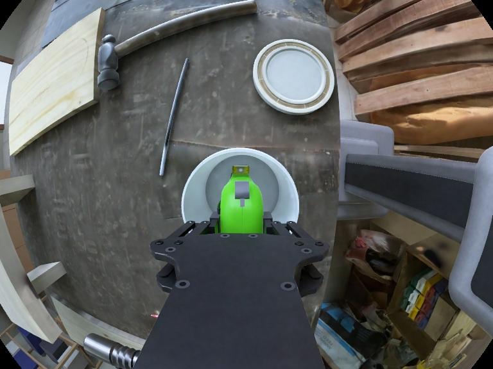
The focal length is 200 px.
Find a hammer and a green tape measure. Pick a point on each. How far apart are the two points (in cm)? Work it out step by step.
Hammer: at (112, 79), depth ≈ 21.5 cm
Green tape measure: at (234, 206), depth ≈ 14.4 cm
Difference in the image plane ≈ 24.9 cm
Depth difference = 21.5 − 14.4 = 7.1 cm
Straight-line distance = √(difference in the image plane² + depth difference²) = √(24.9² + 7.1²) = 25.9 cm
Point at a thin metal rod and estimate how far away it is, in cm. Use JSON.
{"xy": [168, 138], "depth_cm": 25.2}
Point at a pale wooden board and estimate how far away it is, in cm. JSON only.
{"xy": [47, 77], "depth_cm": 21.6}
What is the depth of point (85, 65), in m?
0.218
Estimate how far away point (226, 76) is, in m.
0.242
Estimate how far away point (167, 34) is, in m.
0.223
